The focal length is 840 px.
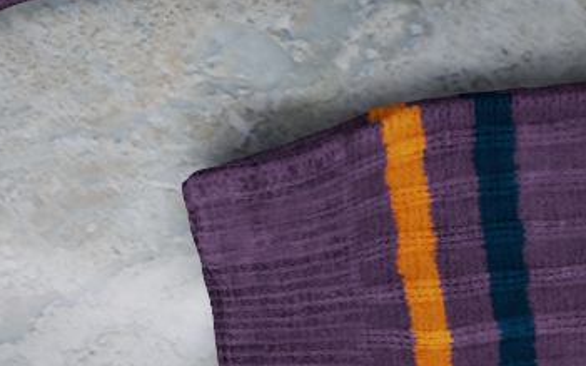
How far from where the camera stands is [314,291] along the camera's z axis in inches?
7.41

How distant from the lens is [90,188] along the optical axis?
0.206m

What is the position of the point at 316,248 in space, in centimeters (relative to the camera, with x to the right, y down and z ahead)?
(0.5, 1.4, 18.5)

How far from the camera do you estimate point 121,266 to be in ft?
0.688

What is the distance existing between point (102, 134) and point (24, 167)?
0.073ft

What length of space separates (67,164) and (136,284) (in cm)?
3.4

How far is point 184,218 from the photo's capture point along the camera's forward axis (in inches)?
8.07

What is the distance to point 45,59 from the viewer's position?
200 millimetres

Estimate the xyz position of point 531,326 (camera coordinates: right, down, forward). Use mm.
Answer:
(53, 32, 186)

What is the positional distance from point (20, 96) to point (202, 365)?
80 mm

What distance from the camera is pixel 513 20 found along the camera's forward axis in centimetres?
18.6

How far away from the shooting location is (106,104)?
20.1cm

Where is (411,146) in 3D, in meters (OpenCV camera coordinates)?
(0.025, -0.008, 0.178)

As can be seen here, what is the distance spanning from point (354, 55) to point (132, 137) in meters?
0.057

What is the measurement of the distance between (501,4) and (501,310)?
0.068m

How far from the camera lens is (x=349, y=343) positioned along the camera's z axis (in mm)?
191

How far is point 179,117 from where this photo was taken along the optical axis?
0.200 metres
